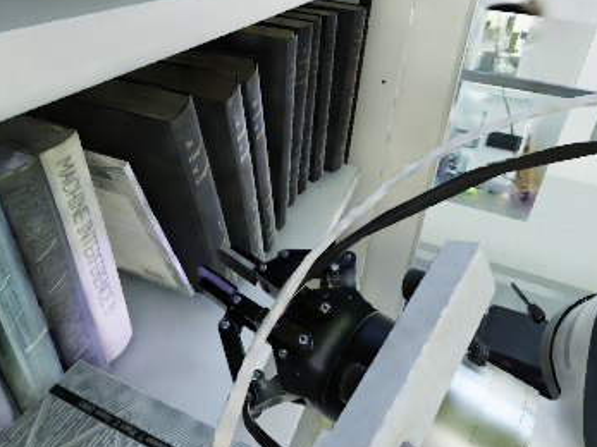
Guess how far the surface at (272, 85) is from the lens. I need it in mm. Just the number.
530

Guess how far the surface at (260, 339) is from the lens. I need it in mm. Just the number.
166

Guess how far the surface at (184, 134) is from the lens. I need it in mm. Just the number.
352

Guess how far the surface at (52, 28) is from the lens. I need it in mm. Just the number.
130

Guess how far the surface at (303, 301) is from the lens. I need it in mm. Just the number.
327

Guess how far the surface at (171, 281) is from the lens. I need it in mm. Just the number.
546

Report the depth value at the surface at (85, 396). I need it in mm. Just the number.
390

how far apart the surface at (260, 339) and the surface at (171, 281)
I need it in mm. Just the number.
404

